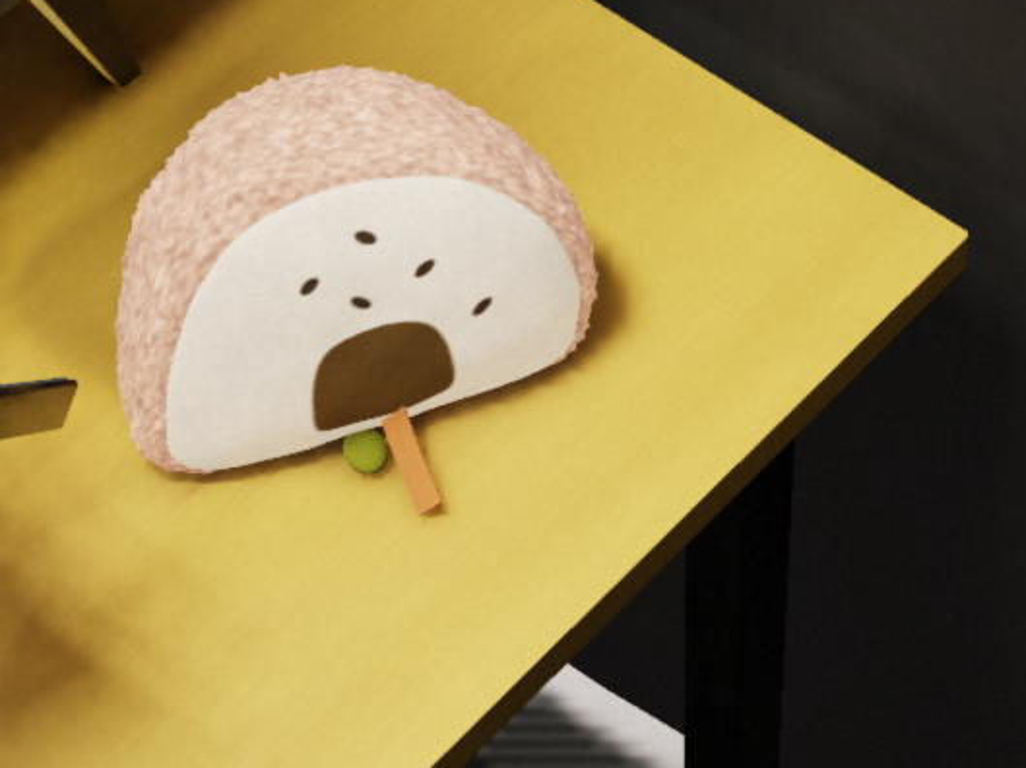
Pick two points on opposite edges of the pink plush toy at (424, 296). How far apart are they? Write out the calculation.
Physical size ≈ 21.3 cm
Endpoints: (126, 244), (589, 325)
Apparent size = √((589 - 126)² + (325 - 244)²) = 470 px
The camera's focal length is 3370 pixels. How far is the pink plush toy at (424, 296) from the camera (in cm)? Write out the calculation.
Depth = focal length · physical size / apparent size = 3370 · 21.3 / 470 = 152.7 cm
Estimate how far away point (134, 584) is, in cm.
149.2
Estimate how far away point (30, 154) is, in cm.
164.0
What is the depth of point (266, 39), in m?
1.687
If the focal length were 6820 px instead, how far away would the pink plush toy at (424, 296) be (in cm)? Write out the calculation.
Depth = focal length · physical size / apparent size = 6820 · 21.3 / 470 = 309.1 cm
